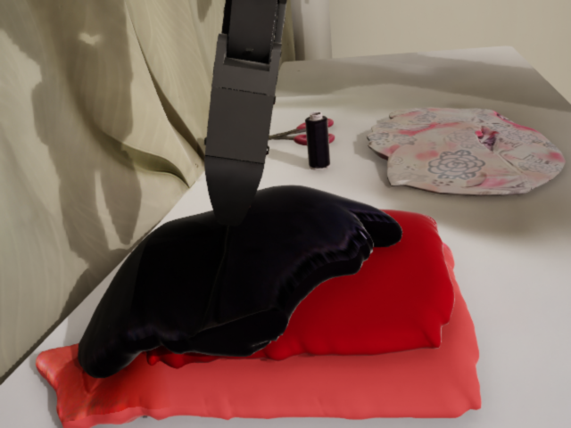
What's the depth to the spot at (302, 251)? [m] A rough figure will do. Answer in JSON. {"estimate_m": 0.26}
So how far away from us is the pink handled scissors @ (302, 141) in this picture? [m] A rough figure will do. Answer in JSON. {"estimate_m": 0.62}
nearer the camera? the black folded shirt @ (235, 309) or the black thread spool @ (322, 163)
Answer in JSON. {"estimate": "black folded shirt"}
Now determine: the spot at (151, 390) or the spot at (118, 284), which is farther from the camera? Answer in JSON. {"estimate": "spot at (118, 284)"}
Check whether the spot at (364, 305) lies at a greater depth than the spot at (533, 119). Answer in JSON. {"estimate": false}
